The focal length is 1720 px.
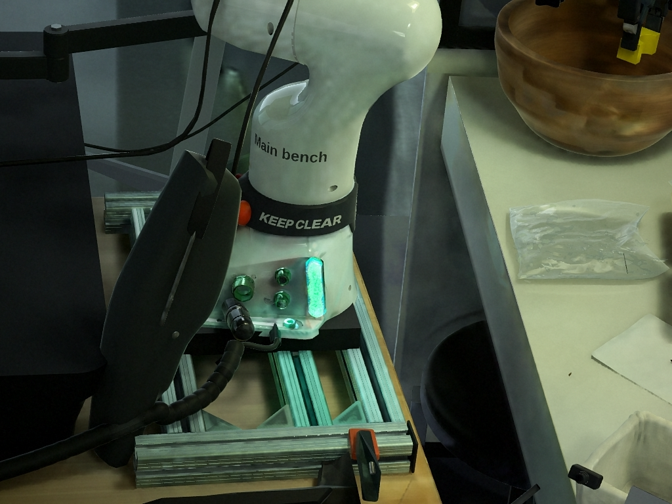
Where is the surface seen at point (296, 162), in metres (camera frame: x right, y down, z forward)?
(-0.039, -0.090, 1.732)

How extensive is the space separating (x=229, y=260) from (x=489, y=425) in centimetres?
79.7

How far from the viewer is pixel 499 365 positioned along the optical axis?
2099 millimetres

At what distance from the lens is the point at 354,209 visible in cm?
179.9

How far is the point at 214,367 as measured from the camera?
1.842m

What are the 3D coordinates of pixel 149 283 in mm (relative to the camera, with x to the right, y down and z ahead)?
(-173, 29, 1594)

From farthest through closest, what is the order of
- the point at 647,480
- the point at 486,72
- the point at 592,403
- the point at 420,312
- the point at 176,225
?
the point at 420,312
the point at 486,72
the point at 592,403
the point at 647,480
the point at 176,225

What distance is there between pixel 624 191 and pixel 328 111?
26.92 inches

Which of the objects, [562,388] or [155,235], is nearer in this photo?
[155,235]

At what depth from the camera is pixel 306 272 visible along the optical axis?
70.06 inches

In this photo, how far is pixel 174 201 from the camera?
1.582m

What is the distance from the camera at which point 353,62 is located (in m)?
1.655

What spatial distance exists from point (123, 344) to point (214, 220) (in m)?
0.149

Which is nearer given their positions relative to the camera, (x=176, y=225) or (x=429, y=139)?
(x=176, y=225)

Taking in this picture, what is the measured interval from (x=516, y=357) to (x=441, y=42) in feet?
2.247

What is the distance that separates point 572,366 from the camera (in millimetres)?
1905

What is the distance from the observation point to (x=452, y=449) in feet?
7.585
